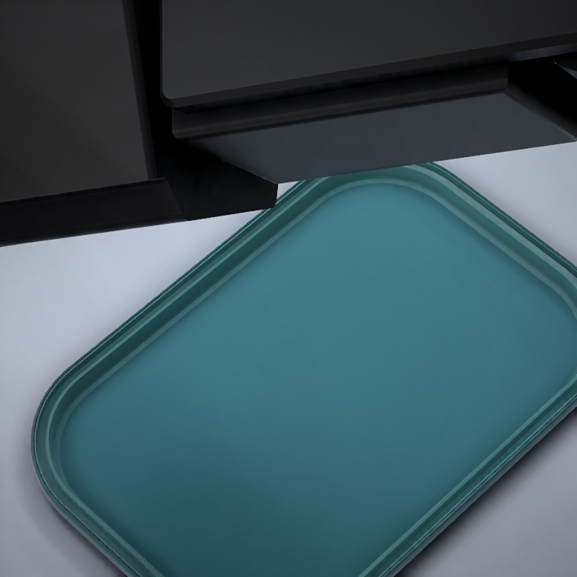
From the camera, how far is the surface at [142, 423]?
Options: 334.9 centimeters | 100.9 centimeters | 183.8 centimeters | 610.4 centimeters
100.9 centimeters
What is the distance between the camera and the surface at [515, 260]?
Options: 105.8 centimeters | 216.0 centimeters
105.8 centimeters
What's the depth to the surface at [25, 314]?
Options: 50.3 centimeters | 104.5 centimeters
104.5 centimeters
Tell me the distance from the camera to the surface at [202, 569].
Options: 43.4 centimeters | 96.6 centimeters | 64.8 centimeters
96.6 centimeters
